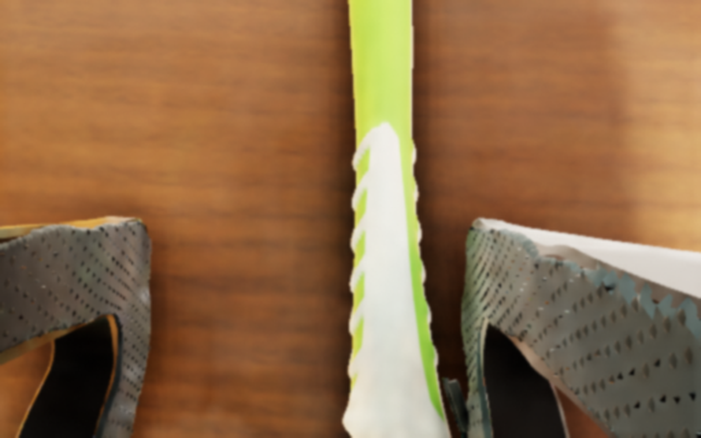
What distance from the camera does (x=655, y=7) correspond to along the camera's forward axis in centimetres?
9.9

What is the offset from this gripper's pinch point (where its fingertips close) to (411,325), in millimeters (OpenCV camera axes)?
(11, 5, -8)

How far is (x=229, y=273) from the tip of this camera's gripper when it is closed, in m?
0.012

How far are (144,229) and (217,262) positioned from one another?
13 mm

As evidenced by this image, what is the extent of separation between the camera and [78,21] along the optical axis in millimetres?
99

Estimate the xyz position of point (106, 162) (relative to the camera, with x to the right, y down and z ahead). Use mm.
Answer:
(-32, -7, 95)

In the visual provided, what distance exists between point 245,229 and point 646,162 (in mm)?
53

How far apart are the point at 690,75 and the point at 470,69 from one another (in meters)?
0.029

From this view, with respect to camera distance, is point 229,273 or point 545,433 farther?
point 229,273

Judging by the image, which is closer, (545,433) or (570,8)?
(545,433)

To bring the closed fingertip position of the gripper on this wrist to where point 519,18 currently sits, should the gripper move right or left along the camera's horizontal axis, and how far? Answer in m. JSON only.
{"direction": "right", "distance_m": 0.028}

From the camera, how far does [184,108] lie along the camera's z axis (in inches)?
3.81

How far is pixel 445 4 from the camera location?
0.326ft

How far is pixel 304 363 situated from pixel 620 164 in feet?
0.157

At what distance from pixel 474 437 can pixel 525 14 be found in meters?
0.056

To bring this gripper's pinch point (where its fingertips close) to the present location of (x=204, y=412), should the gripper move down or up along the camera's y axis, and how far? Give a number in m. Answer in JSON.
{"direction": "down", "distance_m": 0.017}

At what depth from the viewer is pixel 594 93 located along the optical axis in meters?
0.097

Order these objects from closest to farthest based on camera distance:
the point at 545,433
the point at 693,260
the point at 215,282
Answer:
the point at 693,260, the point at 545,433, the point at 215,282

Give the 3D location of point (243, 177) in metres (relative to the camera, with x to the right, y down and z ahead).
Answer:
(-0.014, -0.005, 0.095)

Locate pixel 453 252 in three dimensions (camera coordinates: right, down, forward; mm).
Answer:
(13, 4, 94)

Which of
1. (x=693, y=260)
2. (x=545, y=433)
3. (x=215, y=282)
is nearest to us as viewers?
(x=693, y=260)

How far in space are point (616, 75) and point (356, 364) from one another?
0.171ft

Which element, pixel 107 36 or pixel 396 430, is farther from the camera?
pixel 107 36

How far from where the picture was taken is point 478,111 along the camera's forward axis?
0.318ft

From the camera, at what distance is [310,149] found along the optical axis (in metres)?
0.096

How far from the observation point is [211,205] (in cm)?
9.5

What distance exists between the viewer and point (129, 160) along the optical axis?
0.096 m
